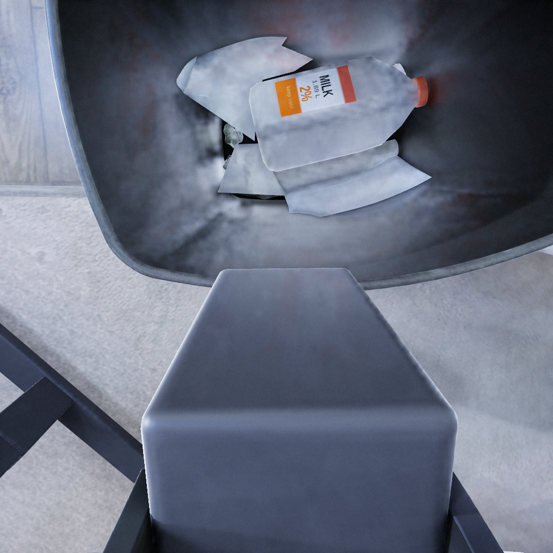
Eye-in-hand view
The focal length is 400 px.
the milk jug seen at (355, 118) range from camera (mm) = 540
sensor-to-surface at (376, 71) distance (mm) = 547
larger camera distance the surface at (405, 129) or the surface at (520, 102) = surface at (405, 129)
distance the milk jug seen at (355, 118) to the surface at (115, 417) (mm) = 844
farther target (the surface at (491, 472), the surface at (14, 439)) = surface at (491, 472)
